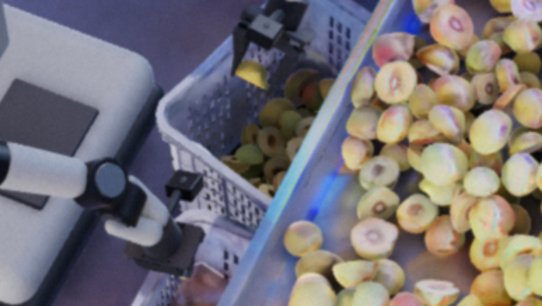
Pixel (249, 97) and pixel (397, 180): distance? [metres] Leave out the unit. Answer: 0.52
Can you tell how far pixel (499, 9) is from the camera? [metres] Leave out the unit. Answer: 3.74
For this image, determine the depth of pixel (399, 301). [metres] Leave out the unit. Answer: 3.46
What distance is pixel (397, 180) from the camera at? [metres] Leave out the unit. Answer: 3.59
What distance separates pixel (369, 135) from the camera? [metres] Leave out the unit. Answer: 3.62
